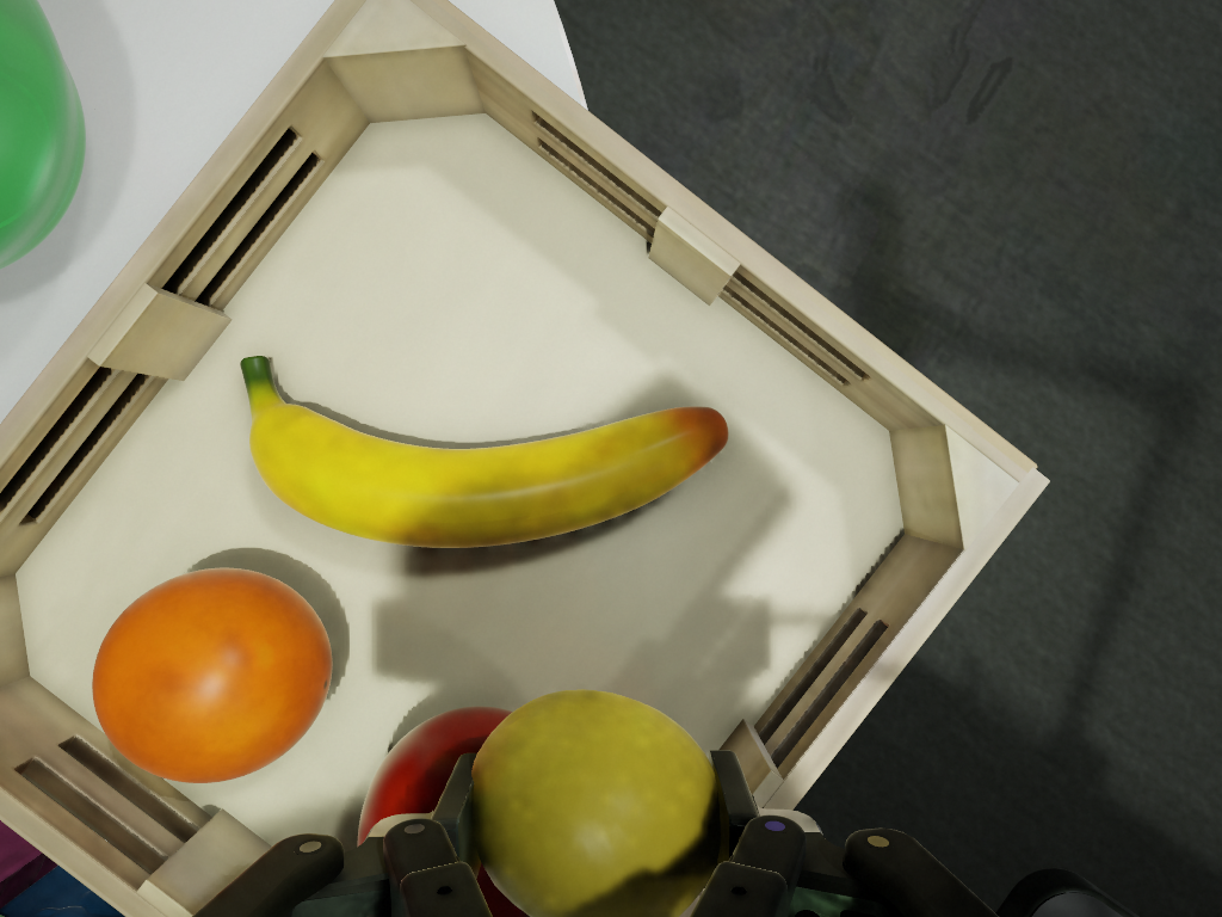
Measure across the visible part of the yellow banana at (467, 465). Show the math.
Physical size ≈ 14.8 cm
Endpoints: (249, 441), (672, 489)
Size in the image = √((672 − 249)² + (489 − 441)²) = 426 px
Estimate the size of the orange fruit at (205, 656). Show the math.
Physical size ≈ 6.8 cm
Endpoints: (179, 575), (245, 774)
Size in the image = √((245 − 179)² + (774 − 575)²) = 210 px
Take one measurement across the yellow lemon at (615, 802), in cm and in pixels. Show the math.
Physical size ≈ 5.6 cm
Endpoints: (472, 802), (719, 802)
Size in the image = 719 − 472 = 247 px
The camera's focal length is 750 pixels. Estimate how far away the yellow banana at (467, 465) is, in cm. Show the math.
Depth = focal length × physical size / size in the image = 750 × 14.8 / 426 = 26.1 cm
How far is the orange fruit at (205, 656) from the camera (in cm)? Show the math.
Depth = focal length × physical size / size in the image = 750 × 6.8 / 210 = 24.3 cm
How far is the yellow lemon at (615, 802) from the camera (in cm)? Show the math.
Depth = focal length × physical size / size in the image = 750 × 5.6 / 247 = 17.0 cm
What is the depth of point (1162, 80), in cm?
104.7
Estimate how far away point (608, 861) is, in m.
0.154
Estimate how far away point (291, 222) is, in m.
0.291
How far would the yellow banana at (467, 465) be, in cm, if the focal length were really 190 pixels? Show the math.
Depth = focal length × physical size / size in the image = 190 × 14.8 / 426 = 6.6 cm
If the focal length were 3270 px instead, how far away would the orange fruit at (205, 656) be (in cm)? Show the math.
Depth = focal length × physical size / size in the image = 3270 × 6.8 / 210 = 105.9 cm
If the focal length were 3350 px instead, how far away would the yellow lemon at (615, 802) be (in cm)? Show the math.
Depth = focal length × physical size / size in the image = 3350 × 5.6 / 247 = 76.0 cm
